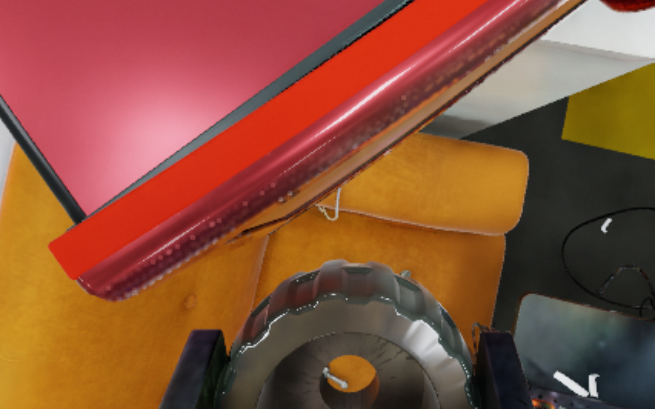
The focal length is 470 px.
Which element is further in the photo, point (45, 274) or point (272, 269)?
point (272, 269)

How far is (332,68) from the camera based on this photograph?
152 millimetres

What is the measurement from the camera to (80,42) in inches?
6.43

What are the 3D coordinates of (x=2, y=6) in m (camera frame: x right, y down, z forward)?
(-0.111, -0.069, 0.166)

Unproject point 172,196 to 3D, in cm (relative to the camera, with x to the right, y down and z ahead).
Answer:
(-4.9, -0.4, 15.9)

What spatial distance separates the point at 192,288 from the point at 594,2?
76.3 cm

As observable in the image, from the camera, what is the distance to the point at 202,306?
0.923 meters

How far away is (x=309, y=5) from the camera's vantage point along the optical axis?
15.5cm

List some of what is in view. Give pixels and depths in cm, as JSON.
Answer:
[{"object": "dark ribbed cylinder", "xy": [368, 312], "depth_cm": 10.3}]

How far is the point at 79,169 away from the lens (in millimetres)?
165

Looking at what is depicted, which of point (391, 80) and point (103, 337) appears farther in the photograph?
point (103, 337)

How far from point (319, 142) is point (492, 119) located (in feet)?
2.791

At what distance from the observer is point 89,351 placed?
0.773m

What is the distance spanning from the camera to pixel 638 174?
4.682 ft

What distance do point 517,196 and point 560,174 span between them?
0.665m

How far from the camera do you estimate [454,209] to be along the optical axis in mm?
933

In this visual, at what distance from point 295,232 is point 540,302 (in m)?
0.546

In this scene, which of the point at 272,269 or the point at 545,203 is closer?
the point at 272,269
